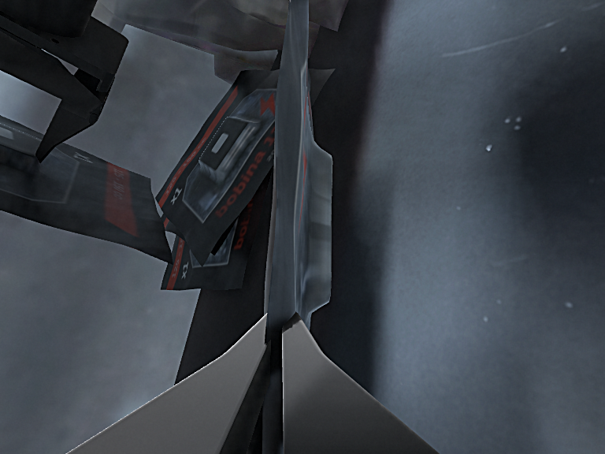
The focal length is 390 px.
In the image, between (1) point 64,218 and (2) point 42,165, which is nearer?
(1) point 64,218

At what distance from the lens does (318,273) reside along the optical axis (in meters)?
0.15

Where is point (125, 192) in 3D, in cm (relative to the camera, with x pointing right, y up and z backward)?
(-15.4, 3.0, -33.7)

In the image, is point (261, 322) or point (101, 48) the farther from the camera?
point (101, 48)

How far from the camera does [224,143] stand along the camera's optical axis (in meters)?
0.39

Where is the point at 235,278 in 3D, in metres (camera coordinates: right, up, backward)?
(-0.065, -0.051, -0.380)

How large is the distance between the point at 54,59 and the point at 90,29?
1.78 inches

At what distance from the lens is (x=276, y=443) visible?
85mm

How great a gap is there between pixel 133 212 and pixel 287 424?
0.939 ft

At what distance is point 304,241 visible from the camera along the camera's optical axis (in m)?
0.14

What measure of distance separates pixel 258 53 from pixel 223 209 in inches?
11.00

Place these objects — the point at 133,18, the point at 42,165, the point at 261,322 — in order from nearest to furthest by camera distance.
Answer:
the point at 261,322, the point at 42,165, the point at 133,18

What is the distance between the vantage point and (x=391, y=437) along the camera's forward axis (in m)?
0.04

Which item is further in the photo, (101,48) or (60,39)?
(101,48)

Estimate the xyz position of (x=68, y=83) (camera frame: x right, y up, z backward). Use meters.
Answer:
(-0.131, 0.080, -0.216)

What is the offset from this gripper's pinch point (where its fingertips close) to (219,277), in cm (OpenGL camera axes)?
(-8.3, -2.6, -30.6)

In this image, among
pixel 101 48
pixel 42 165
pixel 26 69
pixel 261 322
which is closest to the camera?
pixel 261 322

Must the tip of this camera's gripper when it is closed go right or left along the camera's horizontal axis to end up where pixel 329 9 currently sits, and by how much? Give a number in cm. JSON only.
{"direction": "right", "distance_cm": 3.3}

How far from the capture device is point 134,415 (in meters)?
0.05

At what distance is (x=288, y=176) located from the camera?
102mm

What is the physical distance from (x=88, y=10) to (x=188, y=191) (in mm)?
230

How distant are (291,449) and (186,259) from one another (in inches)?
18.82

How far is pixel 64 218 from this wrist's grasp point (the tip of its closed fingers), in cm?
17.8

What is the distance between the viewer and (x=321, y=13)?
15.34 inches

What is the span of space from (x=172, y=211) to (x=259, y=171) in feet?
0.49

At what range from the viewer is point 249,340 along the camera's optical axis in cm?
7.8

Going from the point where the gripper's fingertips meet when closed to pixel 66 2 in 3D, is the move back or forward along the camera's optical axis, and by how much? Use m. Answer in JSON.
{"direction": "forward", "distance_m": 0.091}
